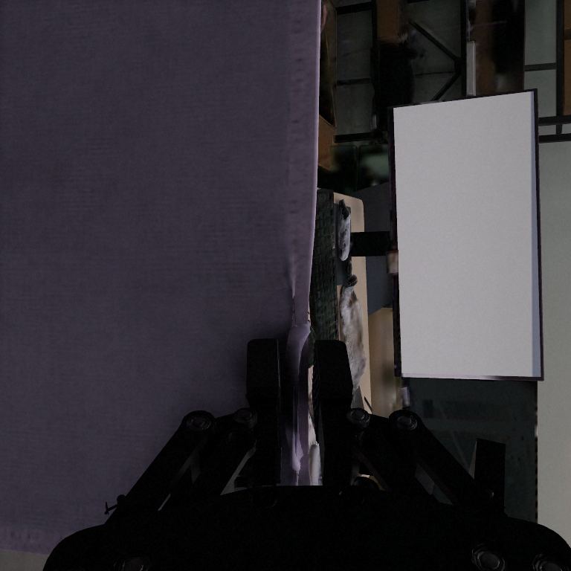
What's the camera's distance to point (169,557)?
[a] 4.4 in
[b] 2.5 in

[a]

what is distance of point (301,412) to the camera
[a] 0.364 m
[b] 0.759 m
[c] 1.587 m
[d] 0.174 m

[d]

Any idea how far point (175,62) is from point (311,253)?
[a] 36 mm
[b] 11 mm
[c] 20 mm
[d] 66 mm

[d]

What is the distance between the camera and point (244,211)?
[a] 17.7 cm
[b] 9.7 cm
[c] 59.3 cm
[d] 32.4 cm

[a]

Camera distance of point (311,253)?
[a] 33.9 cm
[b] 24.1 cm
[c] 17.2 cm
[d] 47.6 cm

[c]

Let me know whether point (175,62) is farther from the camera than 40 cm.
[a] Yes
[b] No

[b]

